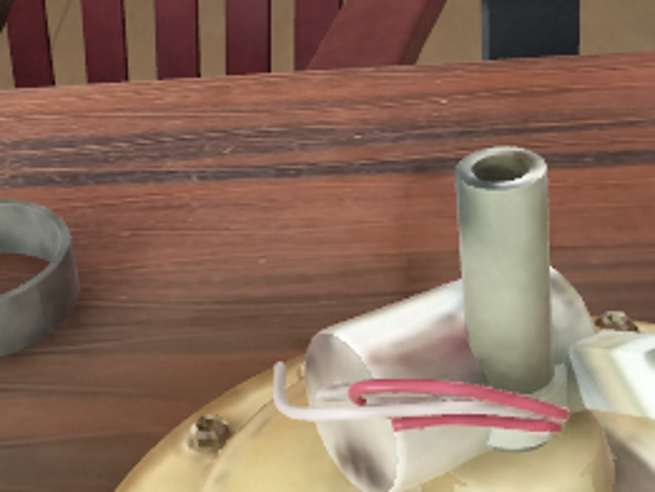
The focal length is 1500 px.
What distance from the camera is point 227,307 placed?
0.472 m

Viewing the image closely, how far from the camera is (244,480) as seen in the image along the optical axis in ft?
0.974

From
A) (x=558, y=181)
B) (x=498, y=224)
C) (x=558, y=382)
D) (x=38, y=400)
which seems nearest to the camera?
(x=498, y=224)

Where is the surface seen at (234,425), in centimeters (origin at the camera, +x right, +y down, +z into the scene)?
(-2.1, 4.1, 34.4)

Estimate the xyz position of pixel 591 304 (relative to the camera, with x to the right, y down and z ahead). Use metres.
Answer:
(0.079, 0.018, 0.460)

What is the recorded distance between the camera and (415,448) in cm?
25.7

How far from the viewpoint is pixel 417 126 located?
56.9cm

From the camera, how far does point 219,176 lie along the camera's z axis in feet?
1.792

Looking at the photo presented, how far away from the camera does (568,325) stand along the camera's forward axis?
27.1 cm

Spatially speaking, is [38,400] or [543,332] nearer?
[543,332]

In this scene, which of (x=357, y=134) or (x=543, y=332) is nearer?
(x=543, y=332)

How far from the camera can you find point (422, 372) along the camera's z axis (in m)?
0.258

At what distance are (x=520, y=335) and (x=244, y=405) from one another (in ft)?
0.358

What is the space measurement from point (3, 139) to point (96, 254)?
0.346ft

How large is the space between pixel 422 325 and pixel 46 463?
0.594ft

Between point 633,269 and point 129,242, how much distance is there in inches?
6.56

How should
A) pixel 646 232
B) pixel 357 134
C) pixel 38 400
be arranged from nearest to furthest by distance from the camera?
pixel 38 400 → pixel 646 232 → pixel 357 134

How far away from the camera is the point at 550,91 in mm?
585

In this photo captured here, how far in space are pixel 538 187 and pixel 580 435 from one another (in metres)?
0.053

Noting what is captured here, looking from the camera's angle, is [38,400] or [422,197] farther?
[422,197]

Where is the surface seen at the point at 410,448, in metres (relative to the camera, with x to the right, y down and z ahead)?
(0.014, 0.034, 0.256)

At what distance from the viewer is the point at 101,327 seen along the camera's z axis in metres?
0.467

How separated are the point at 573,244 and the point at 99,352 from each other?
0.156m
